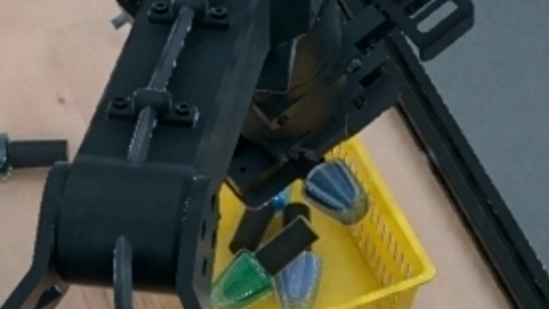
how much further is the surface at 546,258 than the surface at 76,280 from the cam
1509 millimetres

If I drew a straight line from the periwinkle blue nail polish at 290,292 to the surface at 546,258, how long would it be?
1119 millimetres

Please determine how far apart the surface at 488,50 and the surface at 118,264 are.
1741 millimetres

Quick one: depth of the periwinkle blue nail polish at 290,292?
1054 millimetres

